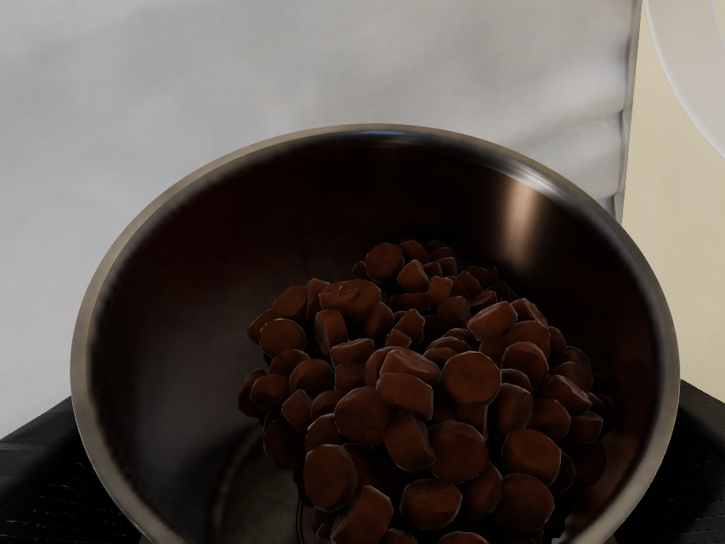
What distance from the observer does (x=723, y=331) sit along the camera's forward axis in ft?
1.600

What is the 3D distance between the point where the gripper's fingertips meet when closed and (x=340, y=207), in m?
0.037

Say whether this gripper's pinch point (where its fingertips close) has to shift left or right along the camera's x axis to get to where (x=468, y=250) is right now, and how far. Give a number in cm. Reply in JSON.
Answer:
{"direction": "right", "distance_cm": 1.8}

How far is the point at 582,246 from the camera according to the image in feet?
0.368

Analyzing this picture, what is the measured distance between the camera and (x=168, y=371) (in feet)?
0.406

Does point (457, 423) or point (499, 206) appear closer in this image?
point (457, 423)

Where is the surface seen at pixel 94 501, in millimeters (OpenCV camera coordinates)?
(-38, 32, 98)

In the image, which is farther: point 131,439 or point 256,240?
point 256,240

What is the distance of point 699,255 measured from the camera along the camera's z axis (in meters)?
0.471

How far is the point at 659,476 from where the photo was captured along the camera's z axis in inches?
3.83

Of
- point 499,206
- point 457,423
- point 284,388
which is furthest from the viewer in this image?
point 499,206

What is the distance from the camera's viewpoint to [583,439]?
94mm

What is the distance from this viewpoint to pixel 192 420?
5.43 inches

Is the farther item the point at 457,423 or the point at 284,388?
the point at 284,388

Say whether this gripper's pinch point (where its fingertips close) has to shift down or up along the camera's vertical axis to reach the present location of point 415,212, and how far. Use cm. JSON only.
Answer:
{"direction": "up", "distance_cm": 3.5}

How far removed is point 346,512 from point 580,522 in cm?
5.3

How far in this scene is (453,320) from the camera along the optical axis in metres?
0.114

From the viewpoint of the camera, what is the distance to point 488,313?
104 millimetres

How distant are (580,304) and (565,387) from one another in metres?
0.027

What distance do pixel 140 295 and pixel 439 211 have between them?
57mm

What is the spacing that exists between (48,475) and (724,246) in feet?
1.476

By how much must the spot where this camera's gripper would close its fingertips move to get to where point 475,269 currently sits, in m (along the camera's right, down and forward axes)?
(0.019, -0.023, 0.006)

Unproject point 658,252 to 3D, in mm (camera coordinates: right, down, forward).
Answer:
(232, -15, 526)

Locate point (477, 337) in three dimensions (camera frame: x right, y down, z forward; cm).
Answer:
(1.8, 1.0, 10.5)

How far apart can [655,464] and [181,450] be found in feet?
0.292

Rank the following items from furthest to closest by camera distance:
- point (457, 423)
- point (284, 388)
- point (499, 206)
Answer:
point (499, 206) > point (284, 388) > point (457, 423)

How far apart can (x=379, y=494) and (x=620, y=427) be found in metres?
0.044
